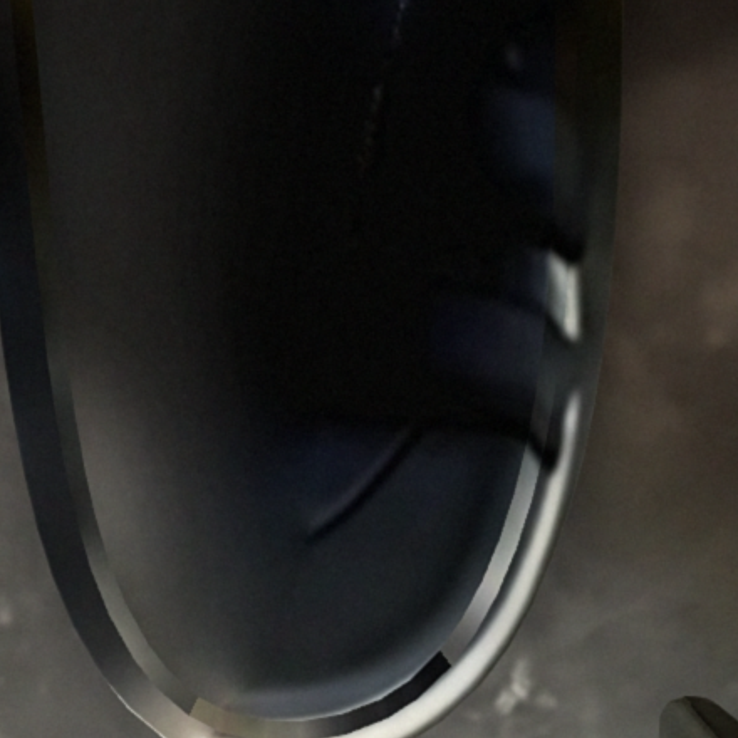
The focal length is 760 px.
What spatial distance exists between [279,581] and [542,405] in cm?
5.2

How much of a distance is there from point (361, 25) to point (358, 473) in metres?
0.067

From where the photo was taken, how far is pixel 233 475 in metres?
0.121

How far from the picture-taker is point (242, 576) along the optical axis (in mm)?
125

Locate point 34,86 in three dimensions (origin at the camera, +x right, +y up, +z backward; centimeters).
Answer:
(-4.8, 4.0, -10.8)

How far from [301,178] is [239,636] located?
0.249ft

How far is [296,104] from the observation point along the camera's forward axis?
111mm

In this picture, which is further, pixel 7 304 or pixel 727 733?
pixel 7 304

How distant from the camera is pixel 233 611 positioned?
126mm

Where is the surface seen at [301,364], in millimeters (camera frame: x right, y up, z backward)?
(-11, 1, -119)

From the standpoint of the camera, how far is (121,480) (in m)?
0.120

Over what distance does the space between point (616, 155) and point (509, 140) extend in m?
0.016

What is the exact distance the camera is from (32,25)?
0.107 m

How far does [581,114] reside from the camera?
11.3 centimetres

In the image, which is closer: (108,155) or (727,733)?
(727,733)

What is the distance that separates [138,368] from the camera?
11.7cm

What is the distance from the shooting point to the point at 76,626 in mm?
121

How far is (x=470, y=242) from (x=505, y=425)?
0.030m

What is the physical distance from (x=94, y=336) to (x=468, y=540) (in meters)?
0.069

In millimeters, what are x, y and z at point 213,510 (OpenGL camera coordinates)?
(-25, -23, -122)

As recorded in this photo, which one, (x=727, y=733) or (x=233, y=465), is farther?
(x=233, y=465)
